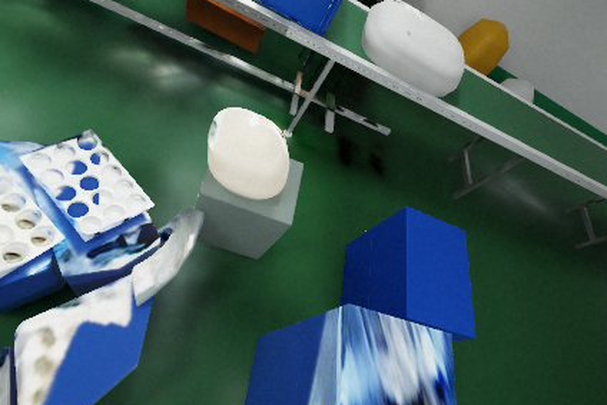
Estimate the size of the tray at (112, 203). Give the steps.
True size ≈ 44.9 cm
Opposite edges: (56, 141), (120, 223)
Size in pixels = √((120 - 56)² + (223 - 141)²) = 104 px
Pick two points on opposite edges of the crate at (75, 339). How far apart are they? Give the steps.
True size ≈ 37.0 cm
Opposite edges: (36, 316), (104, 395)
Size in pixels = √((104 - 36)² + (395 - 316)²) = 104 px
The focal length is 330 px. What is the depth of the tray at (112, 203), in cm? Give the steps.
Distance from the camera = focal length × true size / size in pixels = 330 × 44.9 / 104 = 142.5 cm
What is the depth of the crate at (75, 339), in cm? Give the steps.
Distance from the camera = focal length × true size / size in pixels = 330 × 37.0 / 104 = 117.4 cm
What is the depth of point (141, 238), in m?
1.384
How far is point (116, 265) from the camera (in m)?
1.308
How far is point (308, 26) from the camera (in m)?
1.772
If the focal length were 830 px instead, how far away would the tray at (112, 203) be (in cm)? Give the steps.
Distance from the camera = focal length × true size / size in pixels = 830 × 44.9 / 104 = 358.3 cm
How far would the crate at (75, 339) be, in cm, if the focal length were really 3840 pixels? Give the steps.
Distance from the camera = focal length × true size / size in pixels = 3840 × 37.0 / 104 = 1366.2 cm
